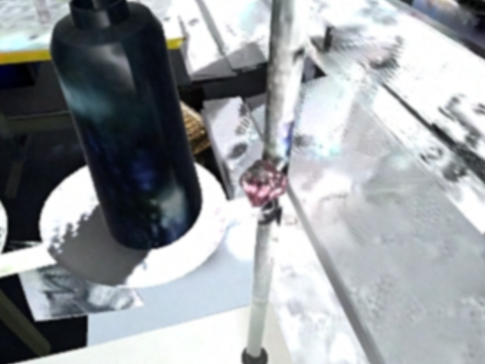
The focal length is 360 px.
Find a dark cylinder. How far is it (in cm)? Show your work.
Position in the image: (151, 138)
Edges: (77, 134), (179, 101)
Size in pixels = sqrt((179 - 77)^2 + (134 - 101)^2) = 107 px
Real size ≈ 5.2 cm
Depth = focal length * real size / size in pixels = 360 * 5.2 / 107 = 17.5 cm
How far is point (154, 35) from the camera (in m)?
0.15
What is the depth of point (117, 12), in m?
0.15
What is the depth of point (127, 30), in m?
0.15
